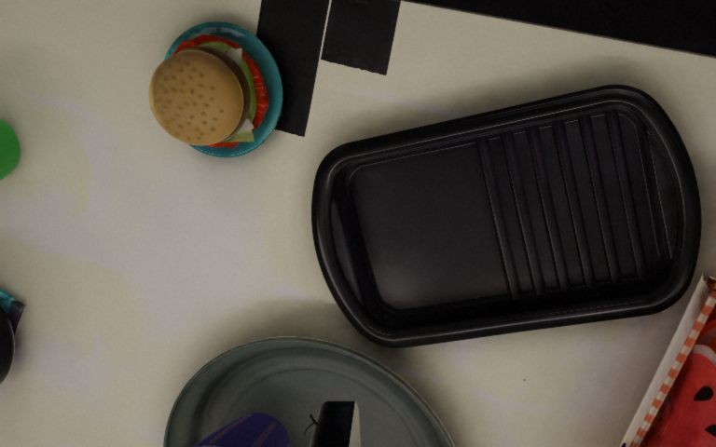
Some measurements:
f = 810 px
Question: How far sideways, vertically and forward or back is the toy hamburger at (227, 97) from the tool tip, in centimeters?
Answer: The move is 15.6 centimeters left, 4.3 centimeters up and 38.1 centimeters forward.

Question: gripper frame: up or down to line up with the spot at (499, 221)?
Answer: For pointing at the spot at (499, 221), the required vertical shift in the gripper's frame is down.

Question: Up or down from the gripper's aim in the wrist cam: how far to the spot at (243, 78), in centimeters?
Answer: Go 5.4 centimeters up.

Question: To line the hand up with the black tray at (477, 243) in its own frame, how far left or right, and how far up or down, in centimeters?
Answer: Aligning the claw with the black tray at (477, 243) in the gripper's own frame takes 1.5 centimeters right and 6.2 centimeters down.

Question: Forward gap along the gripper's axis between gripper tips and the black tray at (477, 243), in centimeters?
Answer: Around 41.1 centimeters forward.

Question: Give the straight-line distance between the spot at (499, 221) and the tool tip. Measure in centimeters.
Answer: Around 40.8 centimeters, I'd say.

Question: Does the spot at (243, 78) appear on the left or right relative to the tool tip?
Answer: Left.

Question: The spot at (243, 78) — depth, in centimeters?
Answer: The depth is 55.4 centimeters.

